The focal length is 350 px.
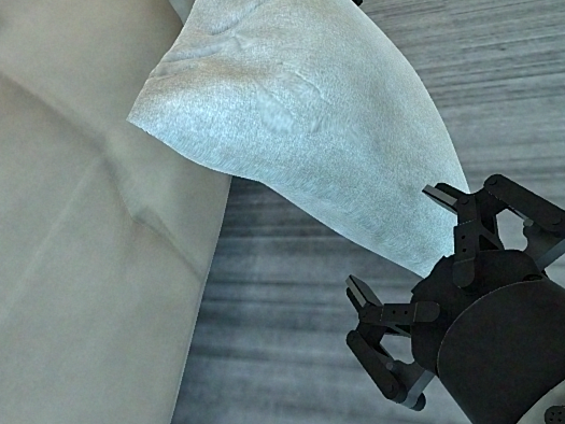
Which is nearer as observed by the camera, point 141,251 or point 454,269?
point 454,269

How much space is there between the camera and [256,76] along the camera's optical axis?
0.197 metres

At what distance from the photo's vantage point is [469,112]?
60.6 centimetres

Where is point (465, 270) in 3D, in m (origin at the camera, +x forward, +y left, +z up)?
(0.193, -0.100, -0.032)

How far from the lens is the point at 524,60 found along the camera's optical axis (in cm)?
65.9

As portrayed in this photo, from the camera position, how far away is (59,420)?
219 millimetres

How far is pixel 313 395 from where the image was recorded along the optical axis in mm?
383

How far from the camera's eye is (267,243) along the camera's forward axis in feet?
1.712

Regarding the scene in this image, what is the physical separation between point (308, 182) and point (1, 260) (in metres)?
0.178

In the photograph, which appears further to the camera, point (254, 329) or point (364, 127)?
point (254, 329)

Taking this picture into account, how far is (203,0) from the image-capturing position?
0.291 m

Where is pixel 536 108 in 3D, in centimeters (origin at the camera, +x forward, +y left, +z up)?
(58.1, -40.9, 16.7)

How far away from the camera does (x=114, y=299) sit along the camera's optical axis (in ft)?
0.883

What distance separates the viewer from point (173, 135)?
0.165m

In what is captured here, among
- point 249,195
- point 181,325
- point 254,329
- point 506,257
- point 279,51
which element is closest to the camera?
point 506,257

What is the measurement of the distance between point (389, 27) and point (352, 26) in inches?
26.07

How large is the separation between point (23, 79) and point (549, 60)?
0.793 m

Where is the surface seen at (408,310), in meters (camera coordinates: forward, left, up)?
(0.213, -0.076, -0.060)

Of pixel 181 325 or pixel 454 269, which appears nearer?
pixel 454 269

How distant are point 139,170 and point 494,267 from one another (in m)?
0.273

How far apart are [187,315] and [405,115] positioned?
289 millimetres

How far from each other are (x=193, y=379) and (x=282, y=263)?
0.189 m

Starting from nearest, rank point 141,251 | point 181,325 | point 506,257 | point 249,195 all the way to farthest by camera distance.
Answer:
point 506,257, point 141,251, point 181,325, point 249,195
